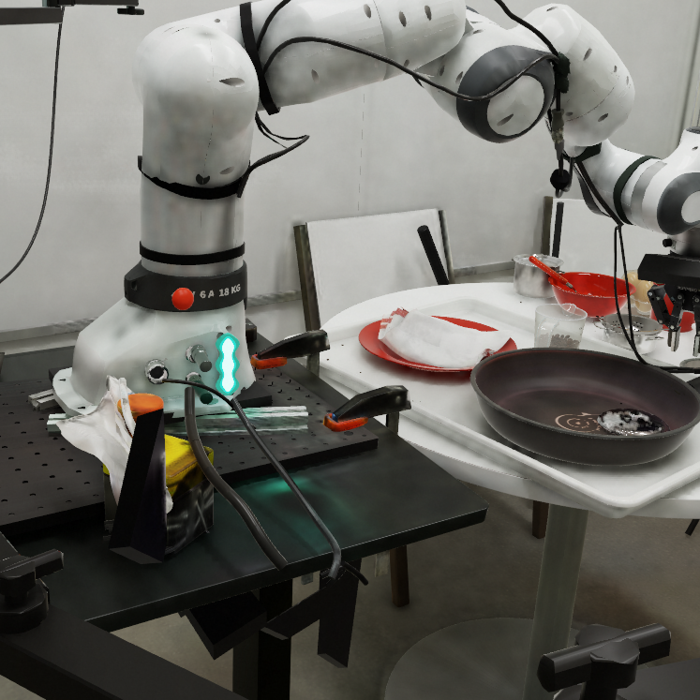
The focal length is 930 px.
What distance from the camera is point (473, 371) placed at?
130.3cm

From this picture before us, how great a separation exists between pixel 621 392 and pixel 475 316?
405 mm

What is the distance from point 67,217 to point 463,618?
1.22 m

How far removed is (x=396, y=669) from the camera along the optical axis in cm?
185.7

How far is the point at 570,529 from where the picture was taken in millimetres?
1584

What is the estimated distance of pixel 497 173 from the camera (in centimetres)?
261.3

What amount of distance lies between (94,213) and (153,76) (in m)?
1.22

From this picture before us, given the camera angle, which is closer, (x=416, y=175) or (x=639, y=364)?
(x=639, y=364)

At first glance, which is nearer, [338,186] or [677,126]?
[338,186]

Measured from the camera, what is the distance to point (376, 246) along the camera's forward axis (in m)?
2.40

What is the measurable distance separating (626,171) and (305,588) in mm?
1239

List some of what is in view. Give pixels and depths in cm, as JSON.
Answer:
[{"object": "red plate", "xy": [372, 343], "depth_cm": 151.0}, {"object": "dark frying pan", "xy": [536, 406], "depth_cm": 133.6}, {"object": "white cloth", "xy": [446, 344], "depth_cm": 149.7}, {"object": "thick cable", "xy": [246, 515], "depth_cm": 75.1}]

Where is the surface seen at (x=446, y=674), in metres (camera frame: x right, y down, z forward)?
(0.191, 0.642, 1.848)

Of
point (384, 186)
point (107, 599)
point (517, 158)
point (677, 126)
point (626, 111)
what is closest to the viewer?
point (107, 599)

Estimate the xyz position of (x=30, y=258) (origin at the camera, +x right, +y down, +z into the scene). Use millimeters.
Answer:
(-675, -194, 1970)

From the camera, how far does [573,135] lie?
3.743 ft

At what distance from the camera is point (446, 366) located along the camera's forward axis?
4.789 ft

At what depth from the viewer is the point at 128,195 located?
2.04 meters
